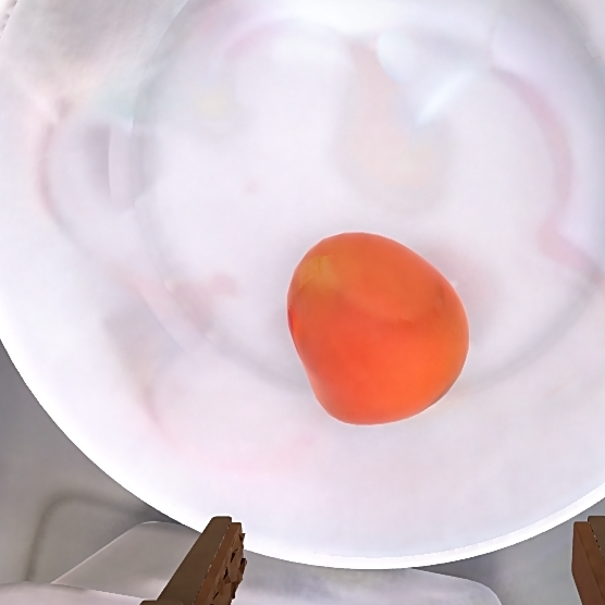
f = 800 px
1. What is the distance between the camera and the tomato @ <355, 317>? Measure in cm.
21.2
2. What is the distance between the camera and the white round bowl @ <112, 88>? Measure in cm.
22.9
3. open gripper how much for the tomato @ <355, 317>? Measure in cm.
5.0
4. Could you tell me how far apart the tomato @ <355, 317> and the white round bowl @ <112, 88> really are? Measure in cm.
9.7
